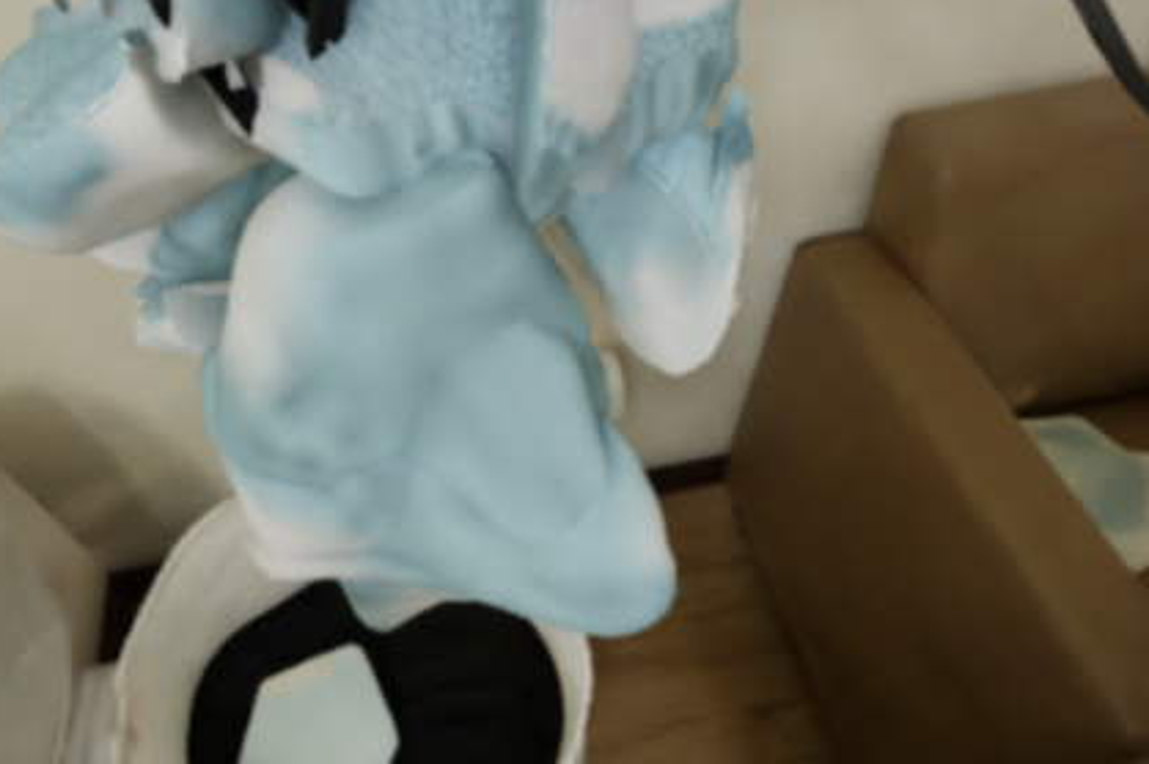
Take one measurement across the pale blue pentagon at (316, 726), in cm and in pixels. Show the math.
Physical span ≈ 15.2 cm
Edge pixels: (253, 711), (396, 747)
Span in the image = √((396 - 253)² + (747 - 711)²) = 147 px
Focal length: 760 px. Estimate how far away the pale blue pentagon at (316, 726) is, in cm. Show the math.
Distance from the camera = focal length × physical span / span in the image = 760 × 15.2 / 147 = 78.6 cm
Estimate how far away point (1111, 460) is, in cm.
103.0
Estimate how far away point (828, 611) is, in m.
1.196
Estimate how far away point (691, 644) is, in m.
1.453
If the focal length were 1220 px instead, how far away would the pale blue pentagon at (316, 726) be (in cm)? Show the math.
Distance from the camera = focal length × physical span / span in the image = 1220 × 15.2 / 147 = 126.1 cm
